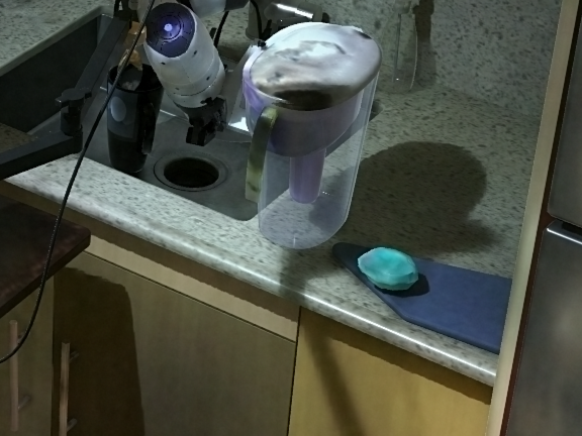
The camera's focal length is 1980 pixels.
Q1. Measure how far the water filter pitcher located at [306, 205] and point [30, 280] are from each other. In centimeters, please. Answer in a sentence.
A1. The distance is about 37 centimetres.

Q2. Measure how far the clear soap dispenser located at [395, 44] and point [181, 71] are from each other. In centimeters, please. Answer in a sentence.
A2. The distance is about 49 centimetres.

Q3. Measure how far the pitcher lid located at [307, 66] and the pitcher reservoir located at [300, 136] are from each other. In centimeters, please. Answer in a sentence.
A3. The distance is about 9 centimetres.

